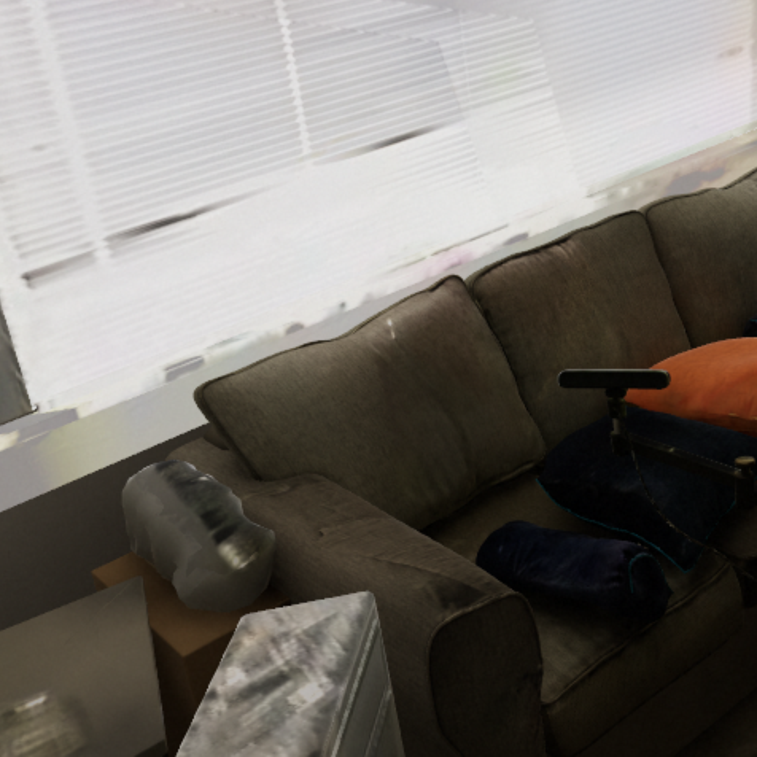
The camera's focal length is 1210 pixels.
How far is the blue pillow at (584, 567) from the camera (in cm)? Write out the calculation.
Actual size: about 39.3 cm
Opposite edges: (485, 540), (674, 592)
Size in the image = sqrt((674 - 485)^2 + (592 - 540)^2) = 196 px
Depth = focal length * actual size / size in the image = 1210 * 39.3 / 196 = 242.6 cm
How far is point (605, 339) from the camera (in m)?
2.931
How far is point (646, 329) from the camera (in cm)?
300.9
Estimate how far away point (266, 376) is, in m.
2.482
